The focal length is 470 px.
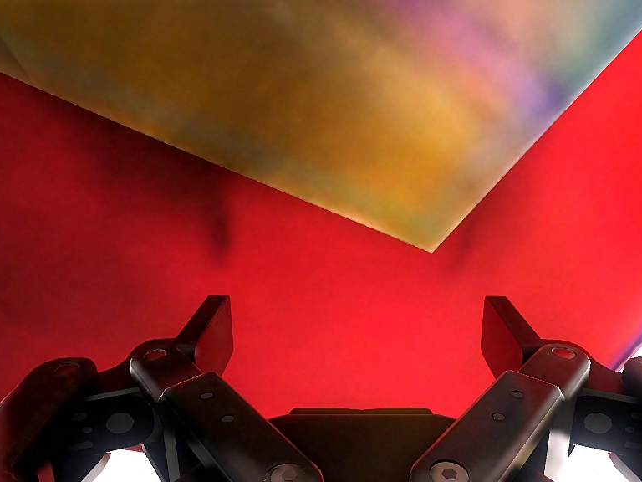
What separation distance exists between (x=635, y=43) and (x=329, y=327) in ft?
0.513

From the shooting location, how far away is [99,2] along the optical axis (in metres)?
0.136

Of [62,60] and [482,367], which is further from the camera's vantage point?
[482,367]

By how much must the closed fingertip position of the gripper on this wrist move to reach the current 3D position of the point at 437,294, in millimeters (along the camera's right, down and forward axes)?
(37, -1, 27)

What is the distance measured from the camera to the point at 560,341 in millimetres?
126

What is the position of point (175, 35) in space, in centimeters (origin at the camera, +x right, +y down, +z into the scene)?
(-4.2, -6.0, 13.9)

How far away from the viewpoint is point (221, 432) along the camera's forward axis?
8.2 cm

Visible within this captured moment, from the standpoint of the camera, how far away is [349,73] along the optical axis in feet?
0.465

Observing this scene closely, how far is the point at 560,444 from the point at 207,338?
93mm

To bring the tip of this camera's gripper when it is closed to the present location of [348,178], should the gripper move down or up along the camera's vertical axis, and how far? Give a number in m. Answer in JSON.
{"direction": "up", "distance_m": 0.045}

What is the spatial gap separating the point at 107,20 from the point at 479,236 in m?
0.145

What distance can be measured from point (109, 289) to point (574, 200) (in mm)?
193

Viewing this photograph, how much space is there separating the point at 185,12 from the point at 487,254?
137 millimetres

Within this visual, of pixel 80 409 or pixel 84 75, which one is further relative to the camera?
pixel 84 75

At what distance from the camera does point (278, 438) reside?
8.0 cm

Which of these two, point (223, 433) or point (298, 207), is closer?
point (223, 433)

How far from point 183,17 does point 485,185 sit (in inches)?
4.24

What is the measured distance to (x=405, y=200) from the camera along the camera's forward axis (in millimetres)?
162

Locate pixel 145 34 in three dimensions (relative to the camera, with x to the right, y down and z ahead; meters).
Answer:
(-0.051, -0.060, 0.140)

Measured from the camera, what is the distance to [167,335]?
220 millimetres

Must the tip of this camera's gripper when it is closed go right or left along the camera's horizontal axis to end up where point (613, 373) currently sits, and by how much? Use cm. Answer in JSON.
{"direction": "right", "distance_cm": 5.8}

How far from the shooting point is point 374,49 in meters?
0.138

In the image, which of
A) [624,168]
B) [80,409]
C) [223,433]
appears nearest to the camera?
[223,433]

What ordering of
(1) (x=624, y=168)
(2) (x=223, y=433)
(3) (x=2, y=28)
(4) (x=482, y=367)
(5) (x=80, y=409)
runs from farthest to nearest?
(4) (x=482, y=367) > (1) (x=624, y=168) > (3) (x=2, y=28) > (5) (x=80, y=409) > (2) (x=223, y=433)

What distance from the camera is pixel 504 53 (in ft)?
0.448

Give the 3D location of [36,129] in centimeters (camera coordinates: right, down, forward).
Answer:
(-9.8, -3.9, 16.8)

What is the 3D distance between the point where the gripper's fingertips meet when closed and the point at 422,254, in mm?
37
